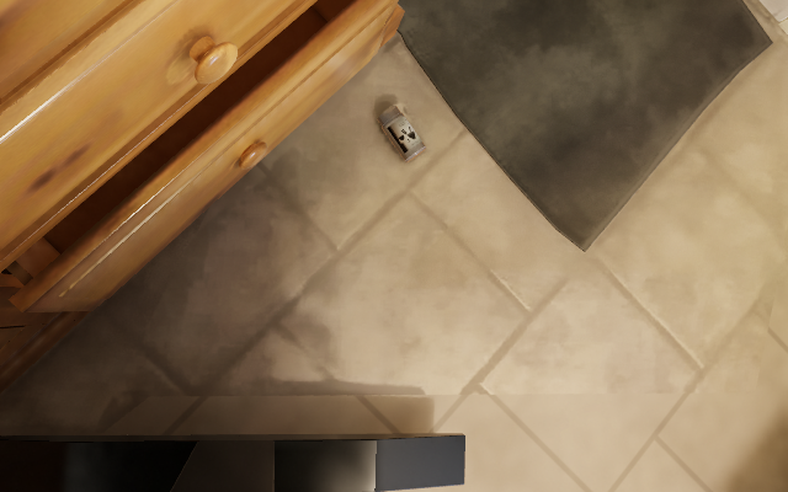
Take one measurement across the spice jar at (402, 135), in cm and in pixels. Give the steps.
True span ≈ 9.1 cm
Endpoints: (385, 110), (417, 156)
Apparent span = √((417 - 385)² + (156 - 110)²) = 56 px
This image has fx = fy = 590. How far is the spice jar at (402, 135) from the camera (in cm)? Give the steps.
Depth = focal length · true span / apparent span = 590 · 9.1 / 56 = 95.9 cm
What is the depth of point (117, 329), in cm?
89.1
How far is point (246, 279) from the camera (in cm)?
93.5
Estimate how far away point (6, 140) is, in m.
0.39
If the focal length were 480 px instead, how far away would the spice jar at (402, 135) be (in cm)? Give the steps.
Depth = focal length · true span / apparent span = 480 · 9.1 / 56 = 78.0 cm
